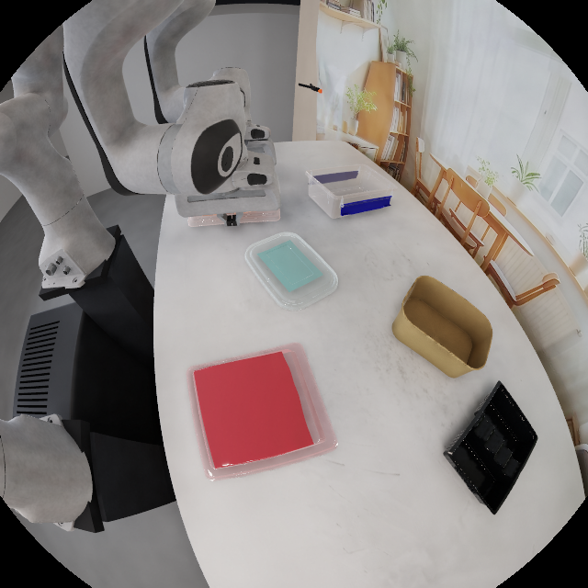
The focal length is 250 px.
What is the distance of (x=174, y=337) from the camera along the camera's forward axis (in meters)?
0.341

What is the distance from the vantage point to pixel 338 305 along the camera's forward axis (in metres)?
0.392

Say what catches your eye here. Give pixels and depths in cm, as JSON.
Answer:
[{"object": "red rectangular slab", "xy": [241, 413], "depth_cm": 26.0}, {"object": "black plastic container", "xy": [476, 449], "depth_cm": 23.9}, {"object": "clear storage box", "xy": [355, 197], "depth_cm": 49.3}, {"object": "clear teal container lid", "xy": [294, 289], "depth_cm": 39.4}]

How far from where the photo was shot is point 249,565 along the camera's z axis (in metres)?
0.159

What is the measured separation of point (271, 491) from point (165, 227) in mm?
542

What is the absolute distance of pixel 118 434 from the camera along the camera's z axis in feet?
1.465

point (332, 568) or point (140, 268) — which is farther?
point (140, 268)

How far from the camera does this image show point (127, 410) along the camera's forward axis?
20.96 inches

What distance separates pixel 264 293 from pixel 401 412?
0.916 ft

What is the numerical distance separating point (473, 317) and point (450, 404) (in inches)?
5.97

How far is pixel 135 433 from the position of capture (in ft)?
1.732

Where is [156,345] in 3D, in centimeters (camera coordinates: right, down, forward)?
(-21.0, 7.9, 33.0)

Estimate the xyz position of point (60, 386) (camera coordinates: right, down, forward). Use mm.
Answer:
(-510, 201, 334)

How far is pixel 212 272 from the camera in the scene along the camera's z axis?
0.421 meters

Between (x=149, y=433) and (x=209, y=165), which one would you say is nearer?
(x=209, y=165)

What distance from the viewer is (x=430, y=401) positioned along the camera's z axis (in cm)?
29.7

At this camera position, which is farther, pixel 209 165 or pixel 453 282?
pixel 453 282

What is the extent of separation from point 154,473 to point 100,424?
182mm
